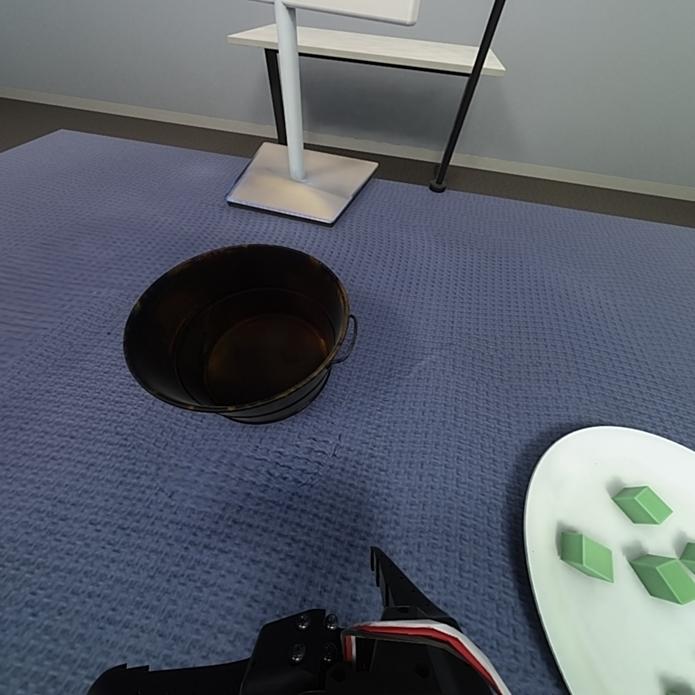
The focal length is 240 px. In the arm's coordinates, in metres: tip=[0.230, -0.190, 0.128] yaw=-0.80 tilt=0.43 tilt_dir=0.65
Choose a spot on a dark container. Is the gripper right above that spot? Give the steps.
Dark container: pixel (216, 340)
Spot straight below the gripper: (347, 540)
Offset right in the picture ≈ -0.152 m
Offset up in the picture ≈ 0.184 m
Picture right, in the arm's axes = (cos(yaw), sin(yaw)) = (cos(-0.80), sin(-0.80)) = (0.697, -0.717)
Picture up, in the arm's axes = (-sin(yaw), cos(yaw)) = (0.717, 0.697)
Move = offset right · picture right + offset up · picture up = -0.152 · (0.697, -0.717) + 0.184 · (0.717, 0.697) = (0.026, 0.237) m
New position = tip + move = (0.230, -0.190) + (0.026, 0.237) = (0.256, 0.047) m
Distance to move = √(0.026² + 0.237²) = 0.238 m
Lined up (within 0.02 m)? 0.238 ≥ 0.02, so no
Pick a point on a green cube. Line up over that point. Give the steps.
Green cube: pixel (601, 565)
Spot straight below the gripper: (347, 540)
Offset right in the picture ≈ 0.180 m
Offset up in the picture ≈ -0.013 m
Picture right, in the arm's axes = (cos(yaw), sin(yaw)) = (cos(-0.80), sin(-0.80)) = (0.697, -0.717)
Picture up, in the arm's axes = (-sin(yaw), cos(yaw)) = (0.717, 0.697)
Move = offset right · picture right + offset up · picture up = 0.180 · (0.697, -0.717) + (-0.013) · (0.717, 0.697) = (0.116, -0.138) m
New position = tip + move = (0.230, -0.190) + (0.116, -0.138) = (0.346, -0.328) m
Distance to move = √(0.116² + (-0.138)²) = 0.180 m
Lined up to begin with (within 0.02 m)? 0.180 ≥ 0.02, so no
